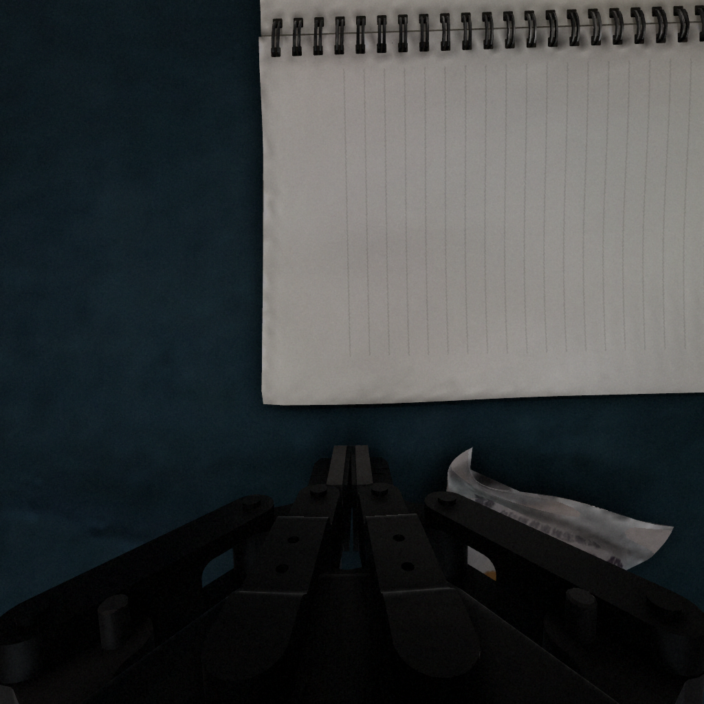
### Need depth of the surface at <223, 87> from the camera. A rough figure will do.
roughly 6 inches

### What's the as-the-crow-flies distance from the surface at <645, 217> to the surface at <198, 135>? A rough figure will do.
roughly 7 inches

### Camera distance of the surface at <86, 161>? A rough figure will do.
roughly 7 inches

### Which lies at the greater depth: the surface at <439, 496> or the surface at <487, 101>?
the surface at <487, 101>

### Does the surface at <293, 594> sit beyond the 6 inches mark from the camera? Reply YES or NO.
NO

### please estimate depth for the surface at <198, 135>
A rough figure will do.
roughly 7 inches

